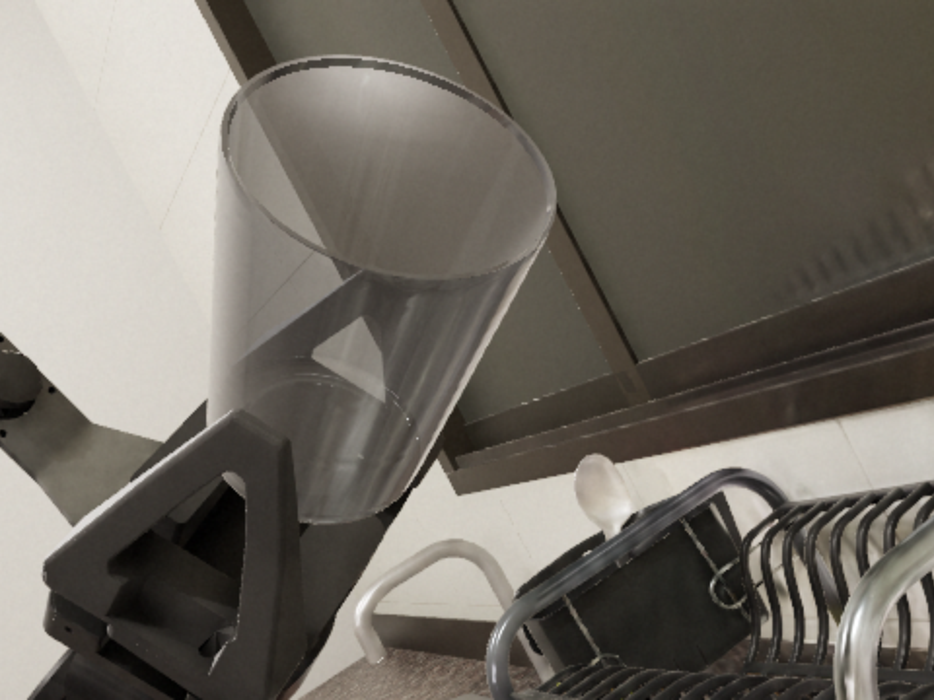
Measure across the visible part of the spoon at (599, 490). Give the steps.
Real span: about 6.0 cm
Endpoints: (580, 460), (622, 524)
Apparent span = sqrt((622 - 580)^2 + (524 - 460)^2) = 77 px
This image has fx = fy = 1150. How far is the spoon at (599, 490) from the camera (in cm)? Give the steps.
Distance from the camera = focal length * real span / apparent span = 1150 * 6.0 / 77 = 89.6 cm
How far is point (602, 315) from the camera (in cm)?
109.4
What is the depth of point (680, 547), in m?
0.872
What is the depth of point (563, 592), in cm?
80.6
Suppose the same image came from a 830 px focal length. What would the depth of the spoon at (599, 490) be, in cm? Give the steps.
Distance from the camera = focal length * real span / apparent span = 830 * 6.0 / 77 = 64.7 cm
